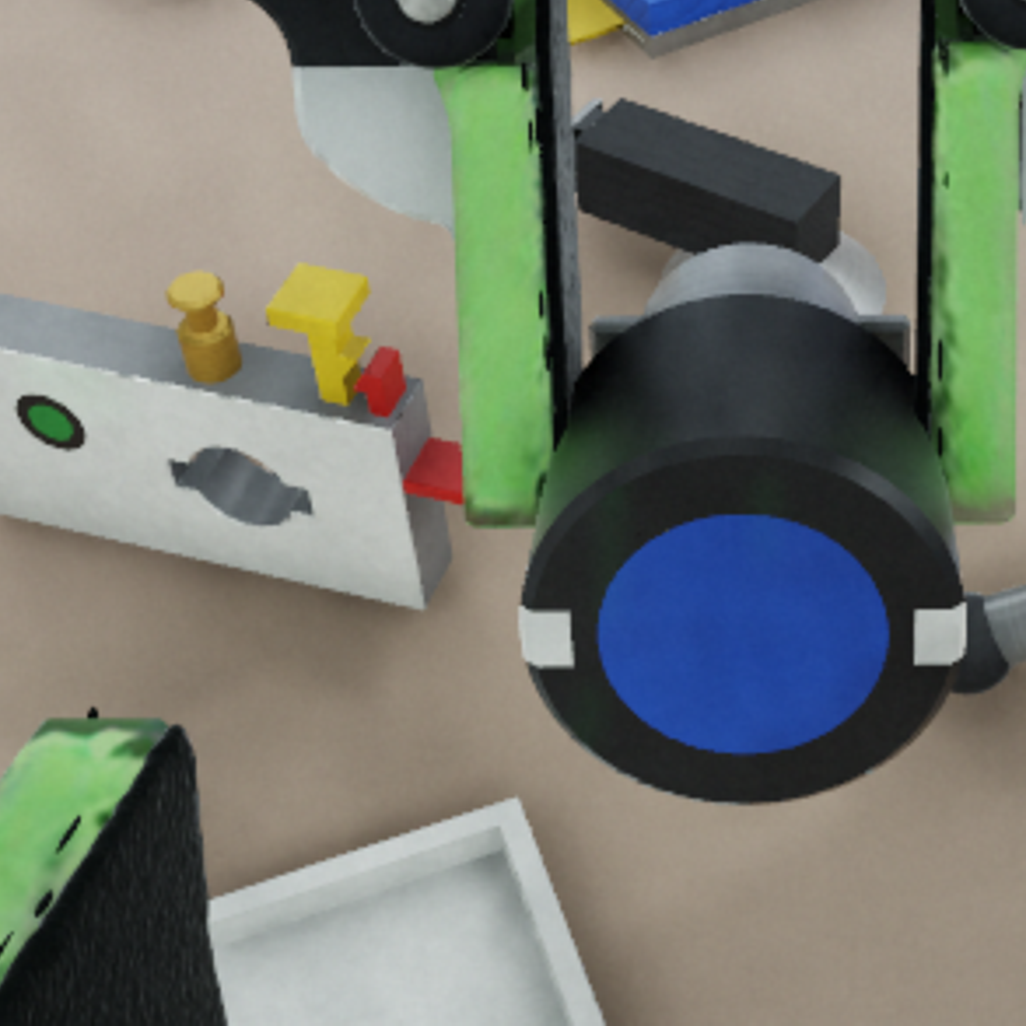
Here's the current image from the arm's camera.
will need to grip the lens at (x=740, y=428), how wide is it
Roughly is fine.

The lens at (x=740, y=428): about 3 centimetres.

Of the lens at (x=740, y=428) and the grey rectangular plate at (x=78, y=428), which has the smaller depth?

Should be the lens.

